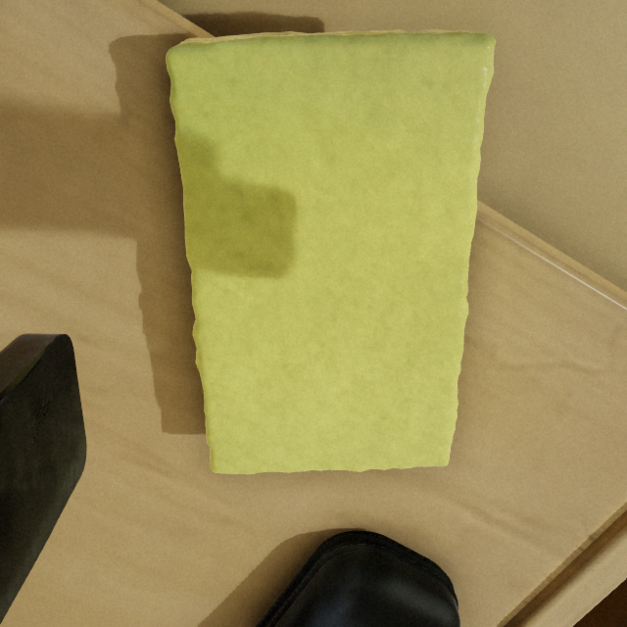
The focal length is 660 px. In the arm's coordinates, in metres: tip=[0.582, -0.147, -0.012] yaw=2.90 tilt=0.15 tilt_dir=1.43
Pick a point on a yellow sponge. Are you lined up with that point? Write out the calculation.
Yellow sponge: pixel (273, 195)
Where the gripper would land: (347, 239)
Gap right in the image ≈ -0.017 m
Gap up in the image ≈ 0.011 m
Image right, in the arm's axes = (cos(yaw), sin(yaw)) = (cos(2.90), sin(2.90)) = (-0.971, 0.239)
Image up, in the arm's axes = (-sin(yaw), cos(yaw)) = (-0.239, -0.971)
Move = gap right · image right + gap up · image up = -0.017 · (-0.971, 0.239) + 0.011 · (-0.239, -0.971) = (0.014, -0.015) m
New position = tip + move = (0.582, -0.147) + (0.014, -0.015) = (0.596, -0.162) m
Length of the move = √(0.014² + (-0.015)²) = 0.021 m
Lined up (within 0.02 m)? 0.021 ≥ 0.02, so no
